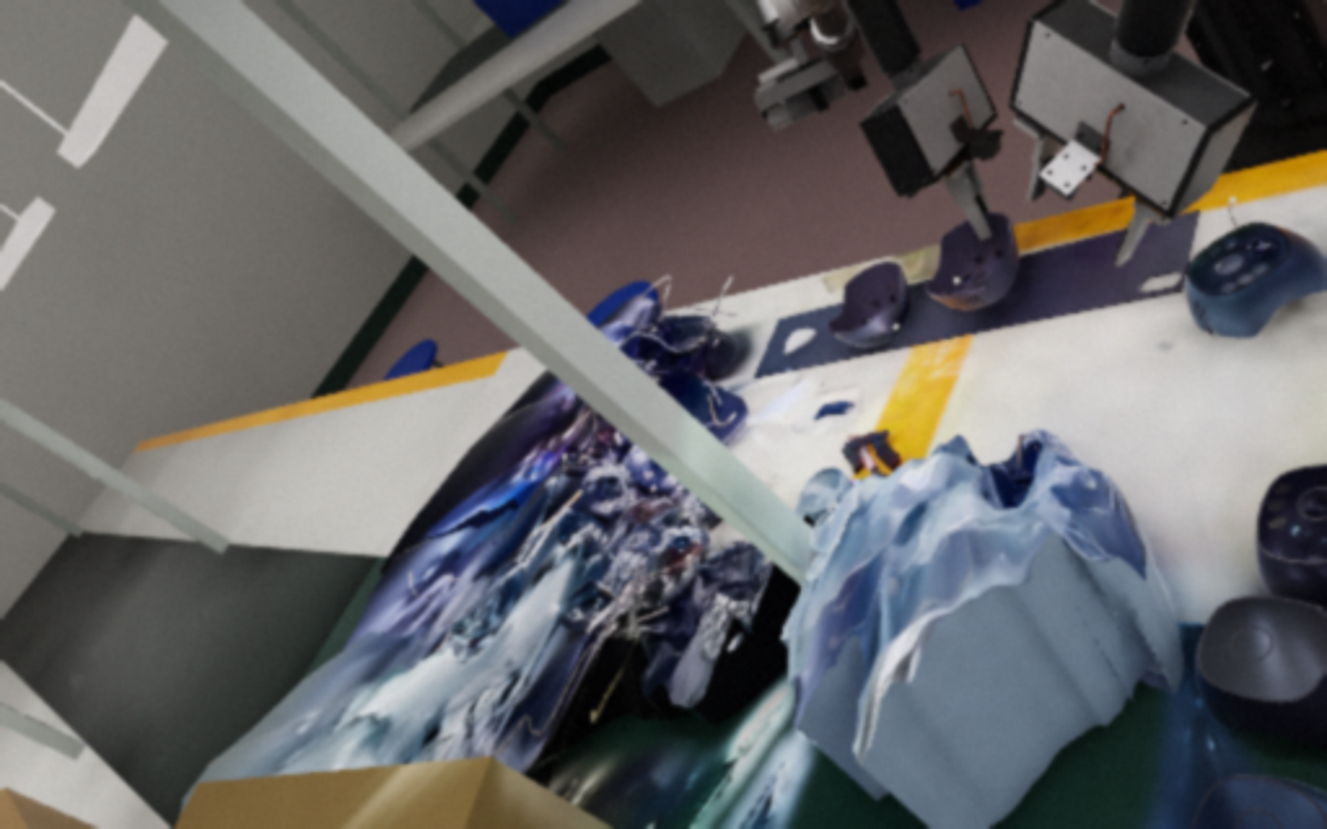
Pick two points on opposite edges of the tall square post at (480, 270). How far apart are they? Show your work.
Physical span ≈ 4.6 cm
Edges: (461, 294), (505, 243)
Span in the image = √((505 - 461)² + (294 - 243)²) = 67 px
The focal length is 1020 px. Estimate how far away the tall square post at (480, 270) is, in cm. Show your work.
Distance from the camera = focal length · physical span / span in the image = 1020 · 4.6 / 67 = 70.0 cm
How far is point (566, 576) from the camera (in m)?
1.139
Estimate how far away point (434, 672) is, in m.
1.234
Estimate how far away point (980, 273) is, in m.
1.030
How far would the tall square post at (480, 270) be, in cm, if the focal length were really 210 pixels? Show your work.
Distance from the camera = focal length · physical span / span in the image = 210 · 4.6 / 67 = 14.4 cm
